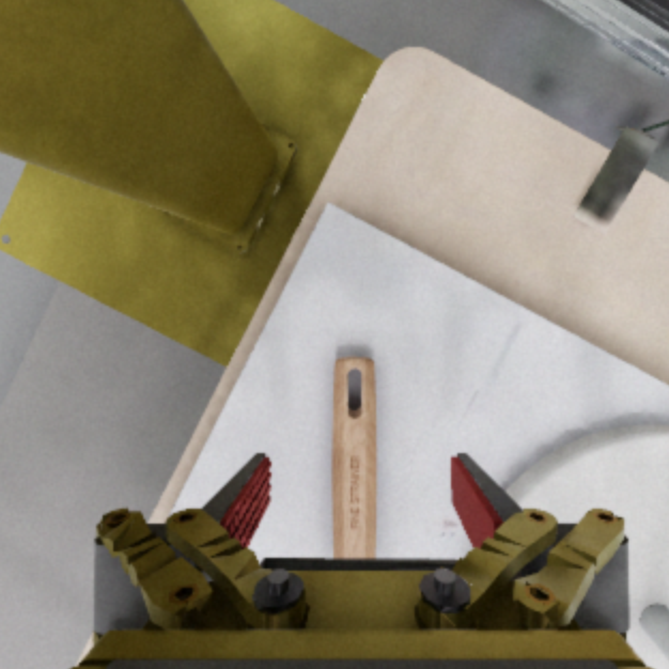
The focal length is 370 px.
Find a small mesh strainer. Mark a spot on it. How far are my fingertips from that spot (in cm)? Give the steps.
Where the fingertips would meet: at (361, 469), depth: about 18.3 cm
Small mesh strainer: at (345, 439), depth: about 19.0 cm
Ahead = object depth - fingertip depth = 19.0 - 18.3 = 0.7 cm
Right of the fingertips: about -0.8 cm
Down from the fingertips: about -1.2 cm
Distance = sqrt(ahead^2 + right^2 + down^2) = sqrt(0.7^2 + (-0.8)^2 + (-1.2)^2) = 1.6 cm
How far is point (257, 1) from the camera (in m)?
0.526
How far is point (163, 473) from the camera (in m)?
0.854
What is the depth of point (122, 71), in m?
0.225
